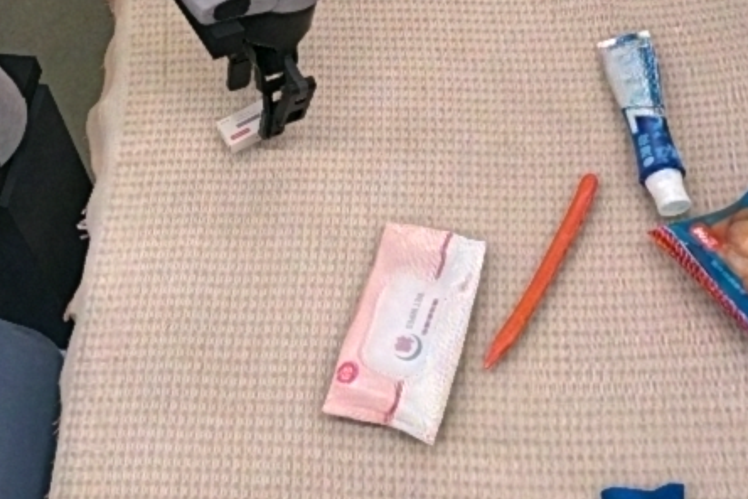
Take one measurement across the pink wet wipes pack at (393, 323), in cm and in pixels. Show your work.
True size ≈ 9.0 cm
Opposite edges: (354, 312), (463, 344)
Size in pixels = √((463 - 354)² + (344 - 312)²) = 114 px
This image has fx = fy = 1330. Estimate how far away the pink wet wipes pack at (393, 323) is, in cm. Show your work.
Depth = focal length · true size / size in pixels = 1330 · 9.0 / 114 = 105.0 cm
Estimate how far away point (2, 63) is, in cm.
130.5
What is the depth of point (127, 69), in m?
1.302
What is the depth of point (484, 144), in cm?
118.5
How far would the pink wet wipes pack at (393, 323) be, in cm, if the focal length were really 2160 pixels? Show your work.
Depth = focal length · true size / size in pixels = 2160 · 9.0 / 114 = 170.5 cm
